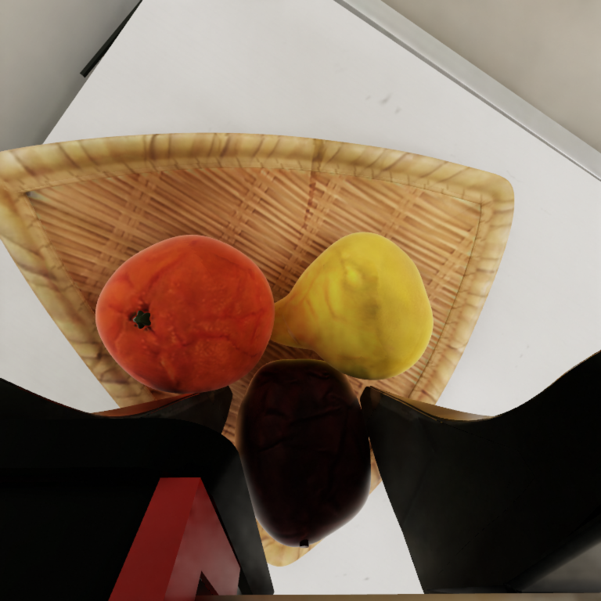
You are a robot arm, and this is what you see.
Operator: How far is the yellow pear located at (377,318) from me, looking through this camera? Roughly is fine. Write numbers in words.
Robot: Nine centimetres
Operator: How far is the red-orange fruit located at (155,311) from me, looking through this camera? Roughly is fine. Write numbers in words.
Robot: Eight centimetres
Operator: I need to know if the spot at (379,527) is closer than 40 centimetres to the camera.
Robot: Yep
